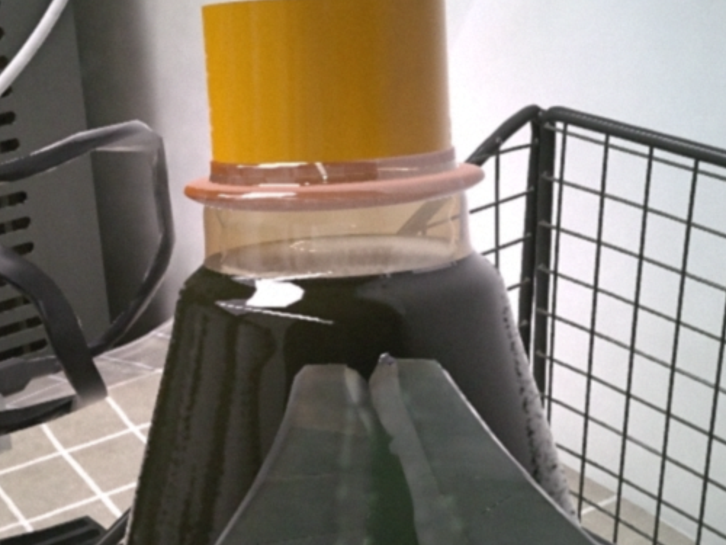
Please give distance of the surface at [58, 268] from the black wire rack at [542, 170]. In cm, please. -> 53.2cm.
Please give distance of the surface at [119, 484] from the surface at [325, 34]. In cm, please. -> 51.3cm.
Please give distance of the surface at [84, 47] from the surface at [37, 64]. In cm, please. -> 15.5cm.
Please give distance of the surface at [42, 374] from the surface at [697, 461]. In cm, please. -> 28.8cm.
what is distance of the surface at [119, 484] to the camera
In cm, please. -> 60.5cm.
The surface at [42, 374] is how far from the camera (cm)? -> 39.3cm.
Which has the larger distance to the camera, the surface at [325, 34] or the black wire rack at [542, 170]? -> The black wire rack at [542, 170].
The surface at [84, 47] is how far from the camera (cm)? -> 90.3cm.
